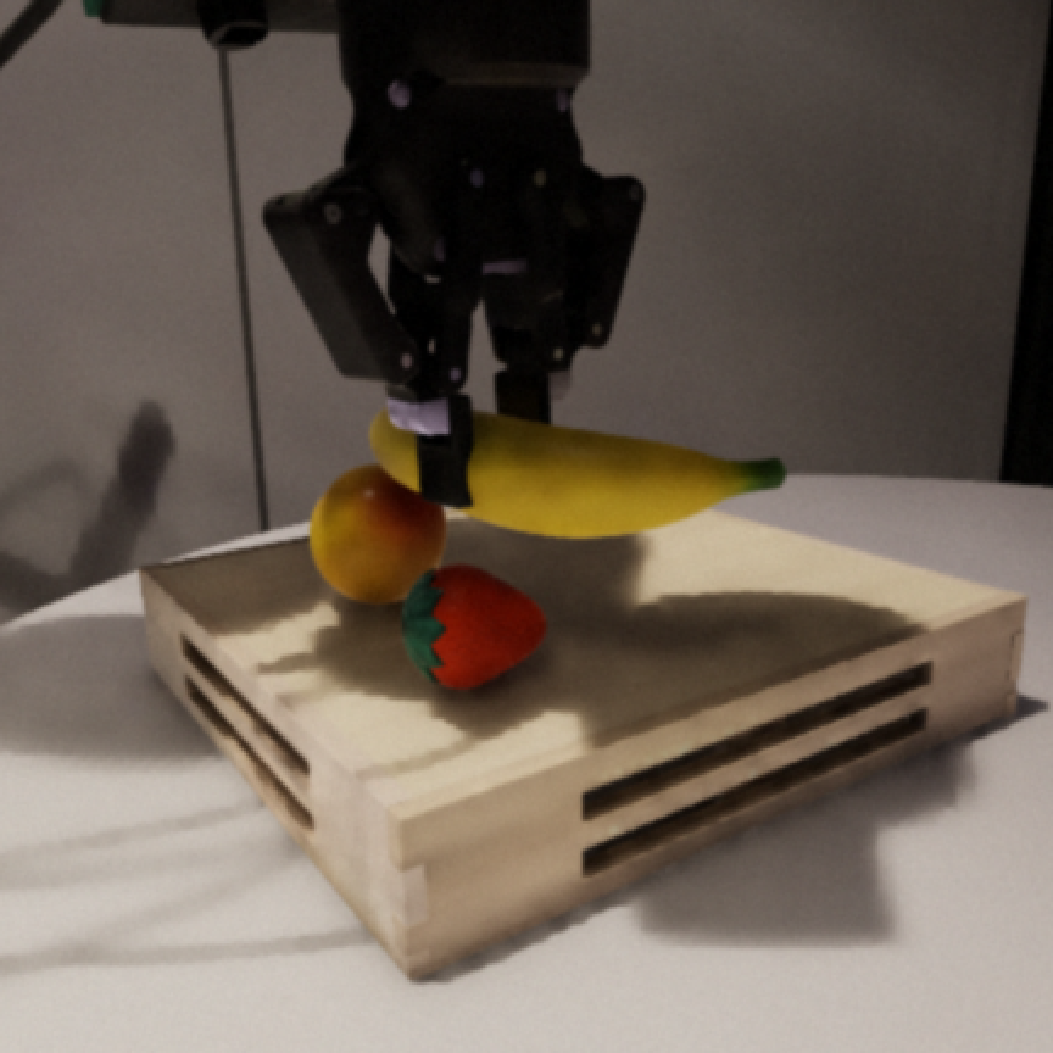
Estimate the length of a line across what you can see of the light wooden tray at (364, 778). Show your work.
Actual size ≈ 32.4 cm
Edges: (243, 778), (1023, 636)
Size in the image = √((1023 - 243)² + (778 - 636)²) = 793 px
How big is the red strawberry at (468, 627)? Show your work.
Actual size ≈ 4.3 cm
Edges: (419, 579), (508, 667)
Size in the image = √((508 - 419)² + (667 - 579)²) = 125 px
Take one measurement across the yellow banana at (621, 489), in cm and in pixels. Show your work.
Actual size ≈ 3.0 cm
Edges: (614, 535), (630, 436)
Size in the image = √((630 - 614)² + (535 - 436)²) = 100 px
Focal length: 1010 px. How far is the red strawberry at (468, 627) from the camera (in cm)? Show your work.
Depth = focal length × actual size / size in the image = 1010 × 4.3 / 125 = 34.7 cm
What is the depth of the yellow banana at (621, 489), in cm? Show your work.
Depth = focal length × actual size / size in the image = 1010 × 3.0 / 100 = 30.3 cm
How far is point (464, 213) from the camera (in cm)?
29.3
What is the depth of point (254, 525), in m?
1.384
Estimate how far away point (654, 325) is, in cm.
130.2
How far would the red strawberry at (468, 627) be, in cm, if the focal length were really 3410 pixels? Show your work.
Depth = focal length × actual size / size in the image = 3410 × 4.3 / 125 = 117.3 cm
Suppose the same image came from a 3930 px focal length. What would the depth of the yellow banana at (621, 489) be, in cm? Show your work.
Depth = focal length × actual size / size in the image = 3930 × 3.0 / 100 = 117.9 cm
